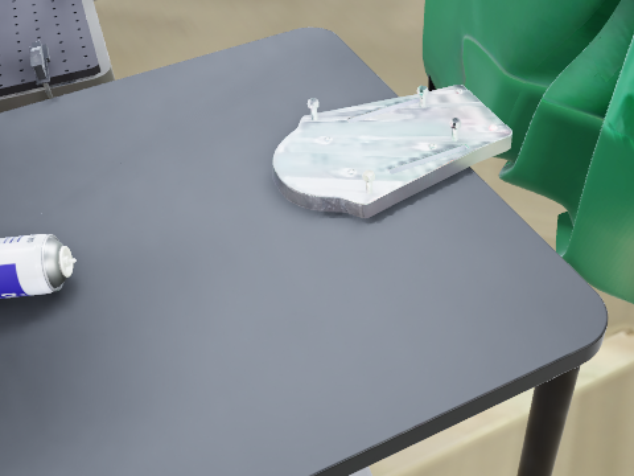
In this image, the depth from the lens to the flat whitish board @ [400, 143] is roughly 85.6 centimetres.
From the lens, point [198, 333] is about 70.4 centimetres away.
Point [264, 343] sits 68.9 centimetres from the camera.
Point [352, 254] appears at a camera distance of 76.3 centimetres.
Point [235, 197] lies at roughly 84.5 centimetres from the camera.
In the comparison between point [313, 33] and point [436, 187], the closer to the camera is point [436, 187].
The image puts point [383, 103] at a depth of 91.8 centimetres.
